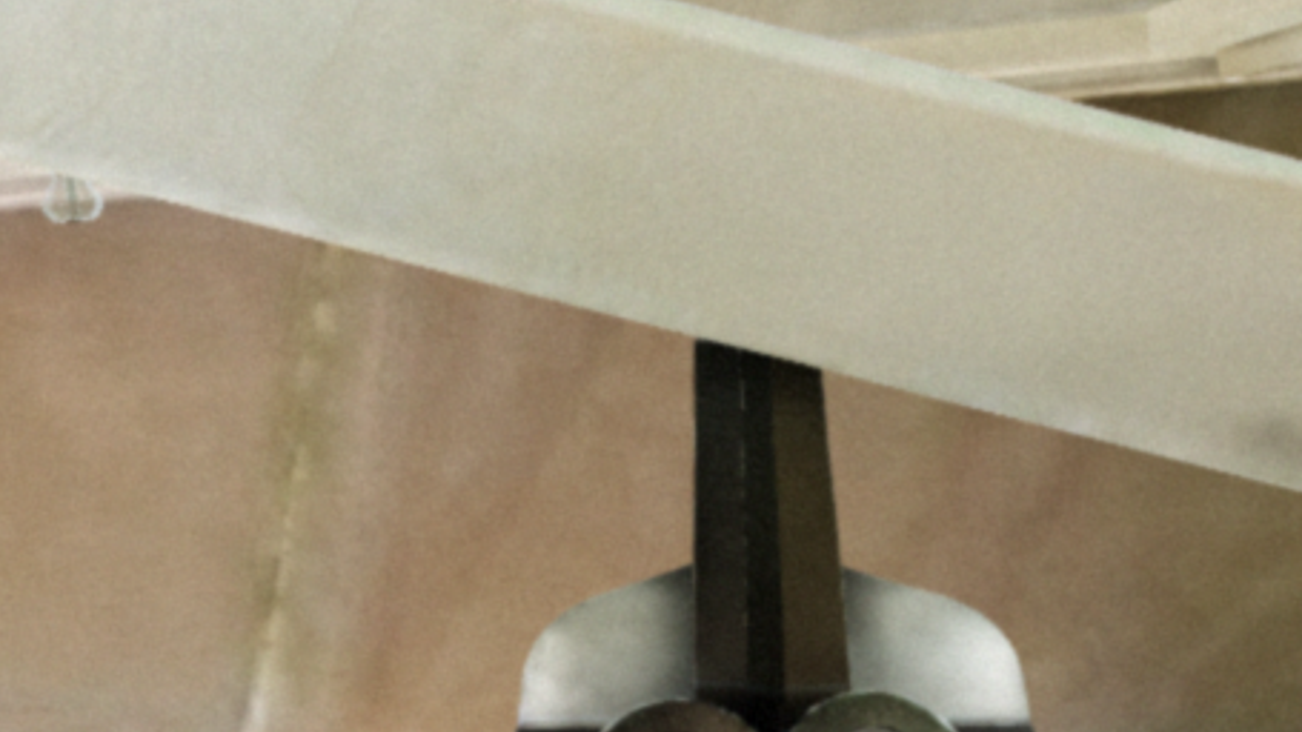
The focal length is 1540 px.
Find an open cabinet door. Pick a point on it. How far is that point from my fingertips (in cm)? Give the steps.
Where the fingertips would meet: at (752, 417), depth ≈ 13.9 cm
Open cabinet door: at (330, 12), depth ≈ 11.9 cm
Ahead = object depth - fingertip depth = 11.9 - 13.9 = -2.0 cm
Right of the fingertips ≈ -3.3 cm
Down from the fingertips ≈ -3.2 cm
Total distance = sqrt(ahead^2 + right^2 + down^2) = sqrt((-2.0)^2 + (-3.3)^2 + (-3.2)^2) = 5.0 cm
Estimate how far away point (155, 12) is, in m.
0.119
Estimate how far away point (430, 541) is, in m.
1.095
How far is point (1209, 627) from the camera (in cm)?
108.7
